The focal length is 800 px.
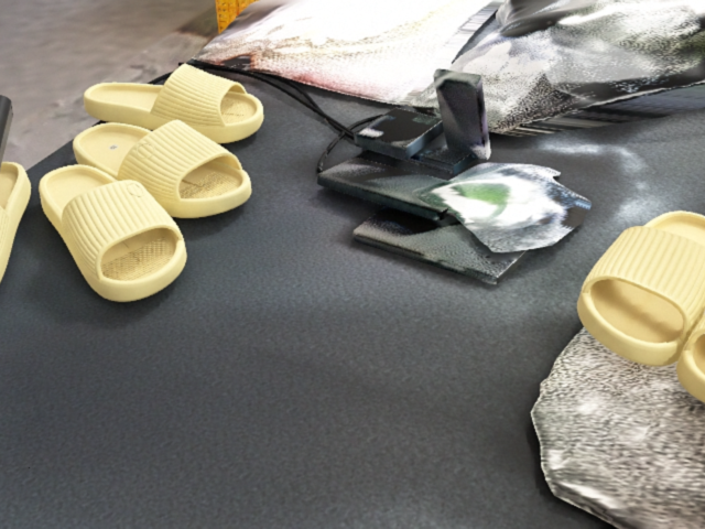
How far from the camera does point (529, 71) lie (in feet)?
3.332

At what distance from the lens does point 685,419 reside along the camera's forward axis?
633mm

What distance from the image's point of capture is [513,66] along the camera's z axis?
1020 millimetres

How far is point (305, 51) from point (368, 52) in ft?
0.311

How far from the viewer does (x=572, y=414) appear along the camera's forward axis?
64.5cm

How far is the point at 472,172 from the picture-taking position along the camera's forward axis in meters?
0.944

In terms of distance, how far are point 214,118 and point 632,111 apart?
0.540m

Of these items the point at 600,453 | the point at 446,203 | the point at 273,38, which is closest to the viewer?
the point at 600,453

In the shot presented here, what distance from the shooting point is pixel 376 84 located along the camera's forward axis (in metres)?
1.136

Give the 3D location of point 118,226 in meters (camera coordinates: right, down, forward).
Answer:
(-0.227, -0.037, 0.777)

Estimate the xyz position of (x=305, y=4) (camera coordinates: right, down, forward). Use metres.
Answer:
(-0.081, -0.448, 1.382)

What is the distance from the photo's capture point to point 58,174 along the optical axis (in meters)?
0.914

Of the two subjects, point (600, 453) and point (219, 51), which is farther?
point (219, 51)

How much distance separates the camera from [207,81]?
1026 mm

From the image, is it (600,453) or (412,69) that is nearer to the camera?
(600,453)

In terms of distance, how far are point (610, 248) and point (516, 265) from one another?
0.350 feet

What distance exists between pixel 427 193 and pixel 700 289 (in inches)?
11.80
